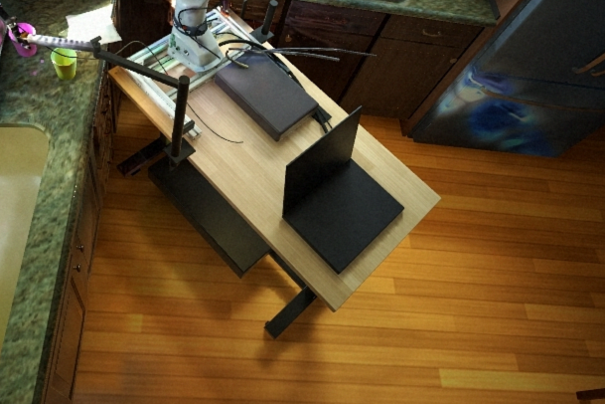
> What is the longest measurement of the power box located at x=252, y=89?
Roughly 0.34 metres
> Depth estimate for the power box located at x=252, y=89, please.
Roughly 1.84 metres
> From the camera, how far is the laptop?
Roughly 1.71 metres
